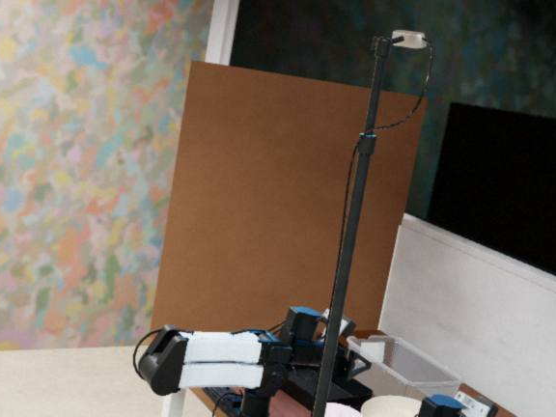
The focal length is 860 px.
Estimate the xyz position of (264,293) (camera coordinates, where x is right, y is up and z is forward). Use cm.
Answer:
(-3.9, -25.4, 256.5)

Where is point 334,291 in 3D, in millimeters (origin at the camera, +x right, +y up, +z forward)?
(110, -161, 1674)

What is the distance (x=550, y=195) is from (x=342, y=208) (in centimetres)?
63.2

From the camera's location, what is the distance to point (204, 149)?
2345mm

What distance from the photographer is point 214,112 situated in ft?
7.656

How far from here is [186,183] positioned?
234.6 centimetres

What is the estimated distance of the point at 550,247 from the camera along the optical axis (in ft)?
7.499

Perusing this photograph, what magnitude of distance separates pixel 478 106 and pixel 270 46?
1316 millimetres

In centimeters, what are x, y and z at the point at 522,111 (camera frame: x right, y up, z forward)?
(68.8, 27.3, 239.8)

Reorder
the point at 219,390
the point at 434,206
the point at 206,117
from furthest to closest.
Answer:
the point at 434,206 → the point at 206,117 → the point at 219,390

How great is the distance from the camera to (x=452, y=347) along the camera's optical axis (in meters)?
2.519

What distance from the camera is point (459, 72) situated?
2629 millimetres

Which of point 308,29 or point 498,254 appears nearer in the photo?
point 498,254

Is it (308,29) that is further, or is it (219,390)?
(308,29)

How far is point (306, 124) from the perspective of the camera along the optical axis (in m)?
2.487

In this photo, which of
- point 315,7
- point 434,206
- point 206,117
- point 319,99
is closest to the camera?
point 206,117

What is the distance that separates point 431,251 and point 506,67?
59.2cm

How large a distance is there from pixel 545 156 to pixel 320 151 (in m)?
0.640

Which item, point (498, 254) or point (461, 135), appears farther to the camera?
point (461, 135)

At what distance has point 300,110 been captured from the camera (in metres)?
2.466

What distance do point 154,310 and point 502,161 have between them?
107.0cm

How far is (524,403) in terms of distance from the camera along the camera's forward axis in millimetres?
2268

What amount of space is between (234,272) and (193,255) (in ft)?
0.478
